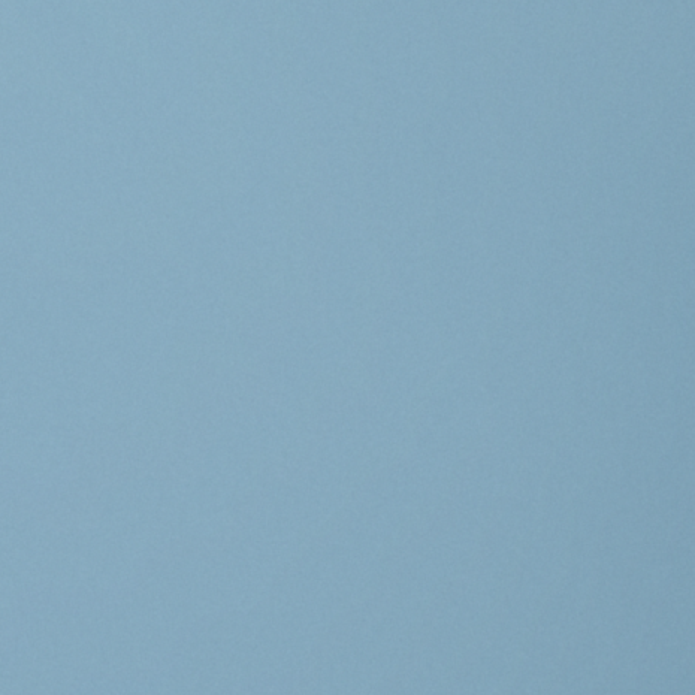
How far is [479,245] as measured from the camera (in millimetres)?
421

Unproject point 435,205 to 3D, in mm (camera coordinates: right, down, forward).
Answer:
(24, -39, 417)

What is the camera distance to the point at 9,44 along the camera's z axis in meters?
0.38

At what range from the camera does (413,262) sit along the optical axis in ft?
1.36

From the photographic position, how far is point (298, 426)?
1.332ft

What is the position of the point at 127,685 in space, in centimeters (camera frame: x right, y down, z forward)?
(-5.6, 8.6, 39.4)

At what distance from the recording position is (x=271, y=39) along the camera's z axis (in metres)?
0.40

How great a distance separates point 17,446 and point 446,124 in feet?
0.47

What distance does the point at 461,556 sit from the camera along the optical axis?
423mm

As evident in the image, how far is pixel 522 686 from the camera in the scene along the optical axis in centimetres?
43.1

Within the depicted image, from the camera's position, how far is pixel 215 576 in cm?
40.0

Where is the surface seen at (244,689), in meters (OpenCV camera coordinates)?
(-0.027, 0.089, 0.404)

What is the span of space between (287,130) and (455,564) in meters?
0.13

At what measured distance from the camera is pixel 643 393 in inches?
17.32
